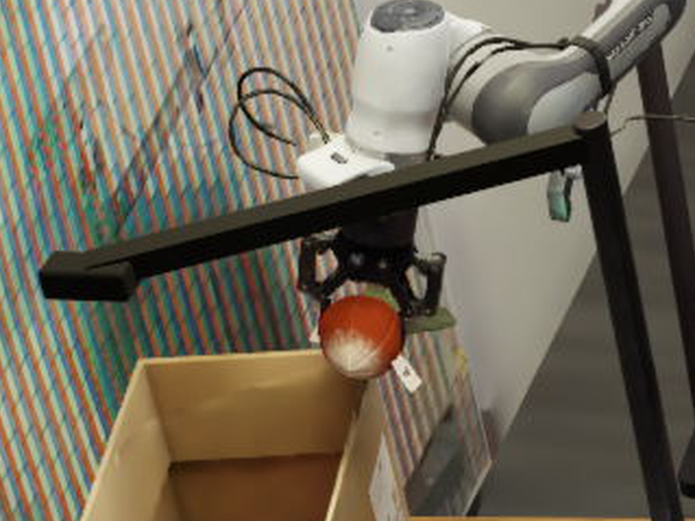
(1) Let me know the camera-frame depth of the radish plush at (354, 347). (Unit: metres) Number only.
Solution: 3.78
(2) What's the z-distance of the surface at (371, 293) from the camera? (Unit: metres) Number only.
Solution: 3.93
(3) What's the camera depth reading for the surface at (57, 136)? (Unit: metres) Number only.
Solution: 4.35
